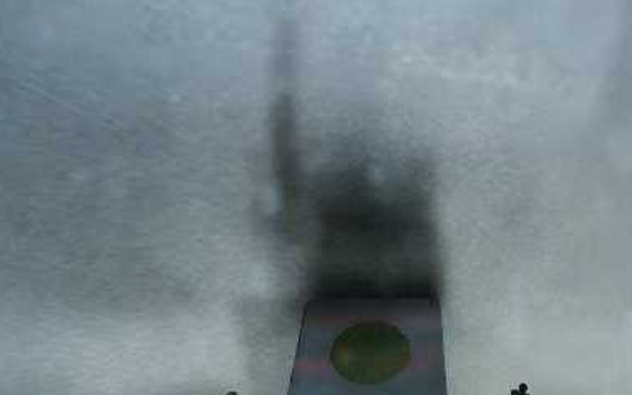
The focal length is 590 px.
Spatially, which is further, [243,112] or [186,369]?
[186,369]

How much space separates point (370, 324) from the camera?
0.15m

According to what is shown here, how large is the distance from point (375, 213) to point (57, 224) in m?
0.08

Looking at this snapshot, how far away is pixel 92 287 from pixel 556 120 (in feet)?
0.42

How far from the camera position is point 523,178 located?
0.13 meters

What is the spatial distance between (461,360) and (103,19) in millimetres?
129

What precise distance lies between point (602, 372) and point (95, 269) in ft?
0.48

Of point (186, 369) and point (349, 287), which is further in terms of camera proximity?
point (186, 369)

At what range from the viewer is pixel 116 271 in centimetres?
16.6

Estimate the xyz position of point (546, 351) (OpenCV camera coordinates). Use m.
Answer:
(0.067, 0.045, 0.165)

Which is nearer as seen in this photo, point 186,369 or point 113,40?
point 113,40

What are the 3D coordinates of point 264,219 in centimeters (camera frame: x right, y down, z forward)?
(-1.2, 0.5, 15.0)

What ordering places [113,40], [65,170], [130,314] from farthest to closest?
1. [130,314]
2. [65,170]
3. [113,40]

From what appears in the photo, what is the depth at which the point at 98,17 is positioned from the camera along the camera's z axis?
0.13 m

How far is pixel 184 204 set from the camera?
0.15m

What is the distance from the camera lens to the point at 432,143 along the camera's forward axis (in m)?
0.13

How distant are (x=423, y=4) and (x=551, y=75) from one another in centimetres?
3.2

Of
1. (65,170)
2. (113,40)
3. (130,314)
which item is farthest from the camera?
(130,314)

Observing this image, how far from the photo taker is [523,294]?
154mm

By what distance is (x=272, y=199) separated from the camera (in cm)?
14.7

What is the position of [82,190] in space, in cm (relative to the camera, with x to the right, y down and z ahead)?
(-5.6, -0.2, 15.2)

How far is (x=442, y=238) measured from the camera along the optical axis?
147 mm

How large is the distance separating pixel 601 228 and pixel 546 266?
1.7cm
